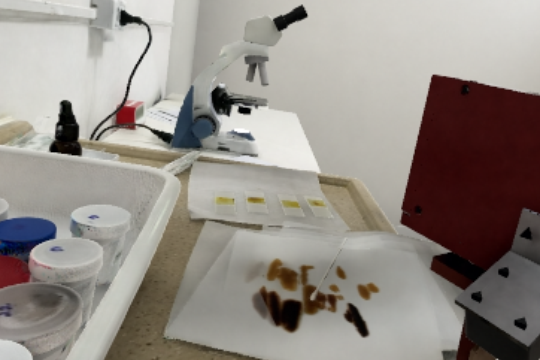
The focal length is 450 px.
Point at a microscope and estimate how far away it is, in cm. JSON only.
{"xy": [193, 133], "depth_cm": 109.2}
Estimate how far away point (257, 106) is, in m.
1.093
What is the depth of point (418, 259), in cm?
47.9
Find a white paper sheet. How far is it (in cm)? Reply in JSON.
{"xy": [279, 177], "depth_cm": 69.9}
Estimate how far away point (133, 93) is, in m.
1.332
